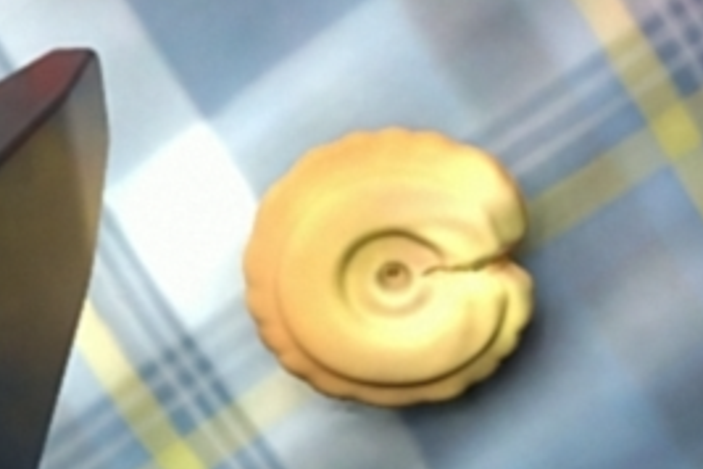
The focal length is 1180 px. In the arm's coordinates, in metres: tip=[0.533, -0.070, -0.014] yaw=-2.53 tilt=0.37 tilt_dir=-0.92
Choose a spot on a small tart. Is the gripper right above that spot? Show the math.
Small tart: at (380, 243)
Spot straight below the gripper: (402, 36)
Offset right in the image ≈ -0.003 m
Offset up in the image ≈ -0.029 m
Image right, in the arm's axes = (cos(yaw), sin(yaw)) = (cos(-2.53), sin(-2.53)) = (-0.819, -0.574)
Image up, in the arm's axes = (-sin(yaw), cos(yaw)) = (0.574, -0.819)
Move = offset right × image right + offset up × image up = -0.003 × (-0.819, -0.574) + (-0.029) × (0.574, -0.819) = (-0.014, 0.025) m
Goal = tip + move = (0.533, -0.070) + (-0.014, 0.025) = (0.519, -0.045) m
Distance to move = √((-0.014)² + 0.025²) = 0.029 m
Lined up (within 0.02 m)? 0.029 ≥ 0.02, so no
